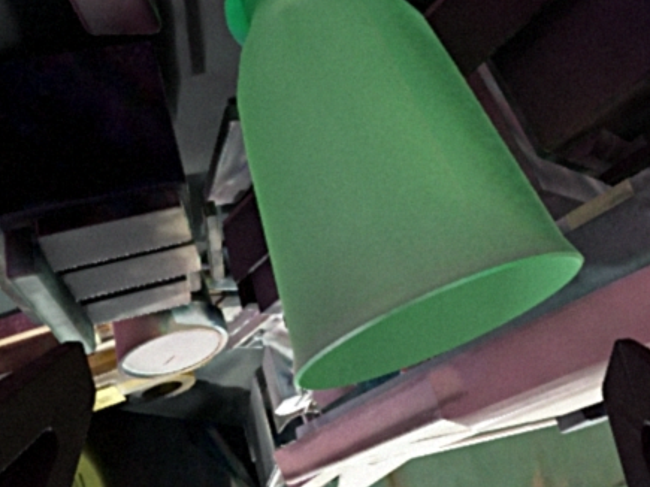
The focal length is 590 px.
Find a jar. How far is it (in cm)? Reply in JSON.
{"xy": [142, 330], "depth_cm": 27.7}
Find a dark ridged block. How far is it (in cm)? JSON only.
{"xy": [93, 171], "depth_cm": 17.0}
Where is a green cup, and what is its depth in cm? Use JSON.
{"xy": [417, 233], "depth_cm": 12.6}
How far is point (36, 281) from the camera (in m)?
0.162
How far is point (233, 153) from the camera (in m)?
0.264
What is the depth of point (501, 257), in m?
0.122
